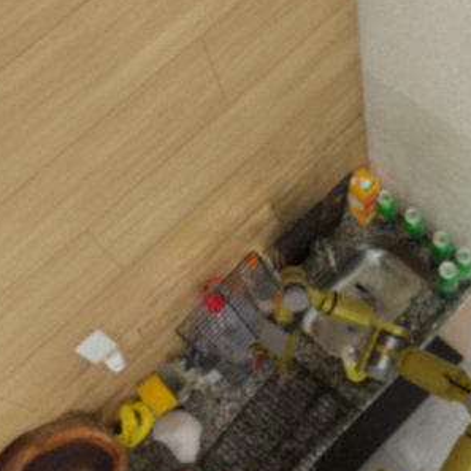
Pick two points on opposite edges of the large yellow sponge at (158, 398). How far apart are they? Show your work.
True size ~ 11.7 cm
Opposite edges: (146, 381), (168, 412)
Size in the image = sqrt((168 - 146)**2 + (412 - 381)**2) = 38 px
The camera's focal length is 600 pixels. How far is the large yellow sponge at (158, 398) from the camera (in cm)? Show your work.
Distance = focal length * true size / size in the image = 600 * 11.7 / 38 = 184.7 cm
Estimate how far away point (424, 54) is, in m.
1.328
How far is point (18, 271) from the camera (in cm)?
116.8
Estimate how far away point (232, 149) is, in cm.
139.7
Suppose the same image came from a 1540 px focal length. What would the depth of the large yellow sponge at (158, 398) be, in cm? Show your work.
Distance = focal length * true size / size in the image = 1540 * 11.7 / 38 = 474.2 cm
